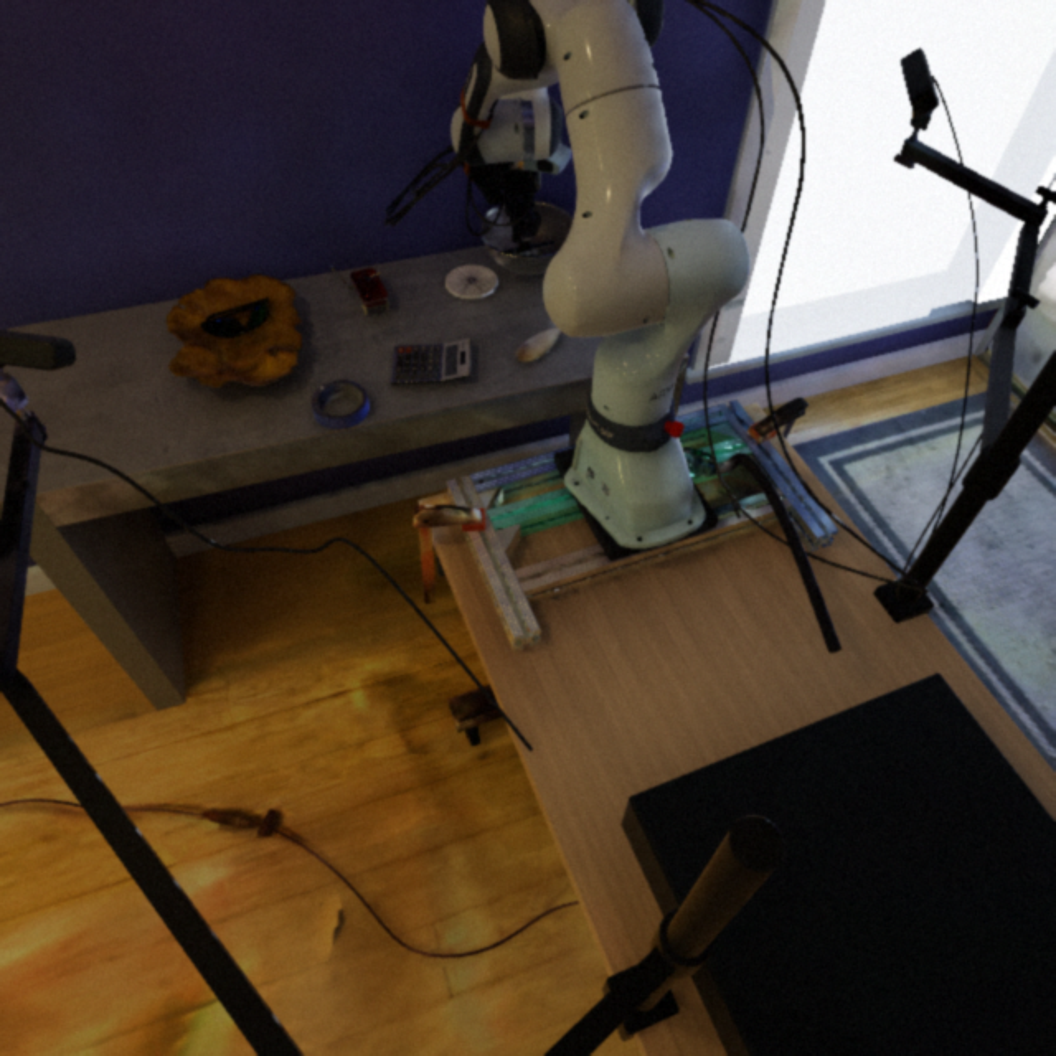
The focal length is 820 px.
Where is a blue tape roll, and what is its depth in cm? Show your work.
Pixel: (363, 406)
Opposite edges: (312, 404), (369, 404)
Size in the image = 369 − 312 = 57 px
Actual size ≈ 9.6 cm
Distance = focal length × actual size ÷ size in the image = 820 × 9.6 ÷ 57 = 138.1 cm
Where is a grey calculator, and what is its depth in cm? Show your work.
Pixel: (413, 362)
Opposite edges: (392, 367), (471, 359)
Size in the image = √((471 − 392)² + (367 − 359)²) = 79 px
Actual size ≈ 14.2 cm
Distance = focal length × actual size ÷ size in the image = 820 × 14.2 ÷ 79 = 147.4 cm
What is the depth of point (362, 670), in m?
1.960
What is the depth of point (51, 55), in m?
1.249
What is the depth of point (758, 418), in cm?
139.0
